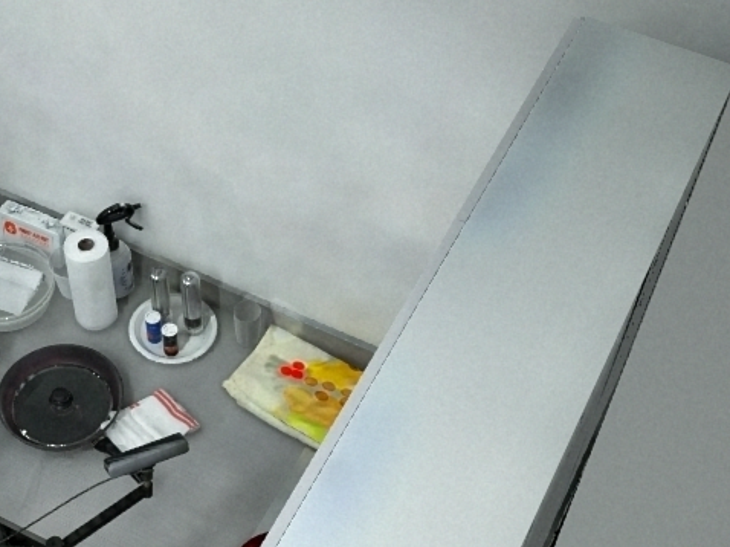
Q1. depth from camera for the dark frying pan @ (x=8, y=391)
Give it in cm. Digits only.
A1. 323

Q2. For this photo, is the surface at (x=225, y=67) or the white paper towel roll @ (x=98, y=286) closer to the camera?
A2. surface at (x=225, y=67)

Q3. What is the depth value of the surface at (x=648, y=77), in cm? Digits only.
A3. 224

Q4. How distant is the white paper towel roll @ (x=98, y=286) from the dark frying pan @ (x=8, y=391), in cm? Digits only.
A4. 35

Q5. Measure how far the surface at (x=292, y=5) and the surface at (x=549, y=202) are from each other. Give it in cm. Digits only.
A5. 82

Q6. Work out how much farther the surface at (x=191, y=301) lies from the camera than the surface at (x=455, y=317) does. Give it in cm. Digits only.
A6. 140

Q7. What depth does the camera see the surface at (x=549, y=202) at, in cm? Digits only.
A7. 204

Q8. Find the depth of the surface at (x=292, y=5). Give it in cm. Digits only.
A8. 261

